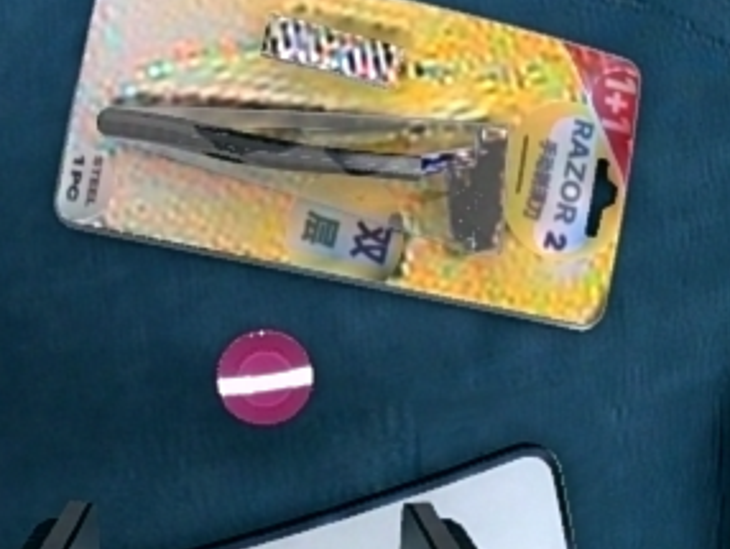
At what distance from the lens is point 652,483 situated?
0.901ft

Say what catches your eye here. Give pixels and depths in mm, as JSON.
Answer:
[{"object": "packaged razor", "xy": [197, 65], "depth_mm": 231}, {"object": "pink magnet", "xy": [282, 371], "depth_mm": 240}]

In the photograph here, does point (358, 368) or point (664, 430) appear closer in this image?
point (358, 368)

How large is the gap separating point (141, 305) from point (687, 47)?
8.42 inches

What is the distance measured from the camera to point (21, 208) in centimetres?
22.9

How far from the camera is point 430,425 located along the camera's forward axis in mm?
257

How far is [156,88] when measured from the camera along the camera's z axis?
230 millimetres

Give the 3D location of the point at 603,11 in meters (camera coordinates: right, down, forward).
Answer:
(0.086, -0.092, 0.257)

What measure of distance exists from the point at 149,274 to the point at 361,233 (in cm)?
6.8

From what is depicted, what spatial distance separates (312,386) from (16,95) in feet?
0.44

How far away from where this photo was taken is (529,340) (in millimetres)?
261

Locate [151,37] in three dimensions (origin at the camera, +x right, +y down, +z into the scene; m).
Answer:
(-0.065, -0.074, 0.228)

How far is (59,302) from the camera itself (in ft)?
0.77

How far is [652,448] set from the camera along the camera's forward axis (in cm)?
27.3

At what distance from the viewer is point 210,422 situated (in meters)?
0.24

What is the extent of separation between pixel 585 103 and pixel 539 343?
0.270 feet

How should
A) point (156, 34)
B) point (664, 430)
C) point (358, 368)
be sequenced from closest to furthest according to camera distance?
point (156, 34) → point (358, 368) → point (664, 430)
